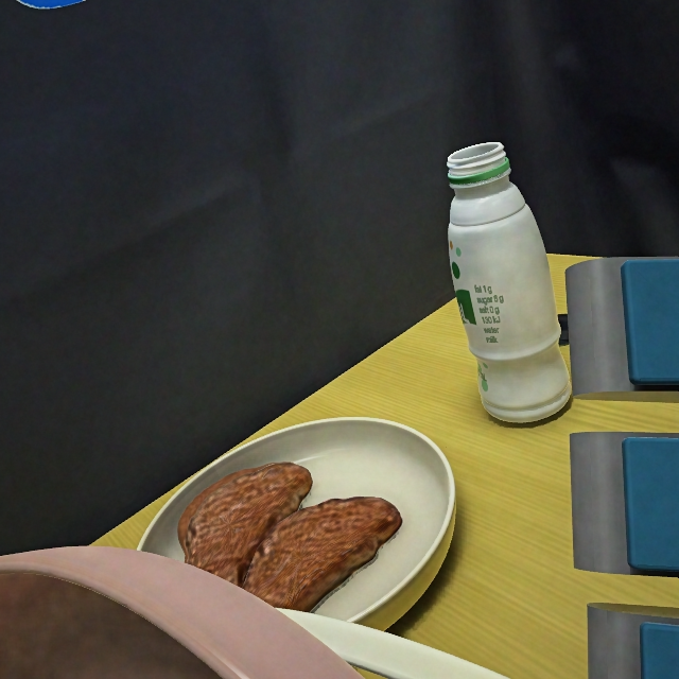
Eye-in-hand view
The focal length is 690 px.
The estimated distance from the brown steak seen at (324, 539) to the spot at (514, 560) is 114 mm.
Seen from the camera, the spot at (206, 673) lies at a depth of 141 mm.
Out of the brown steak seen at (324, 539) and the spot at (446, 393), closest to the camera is the brown steak seen at (324, 539).
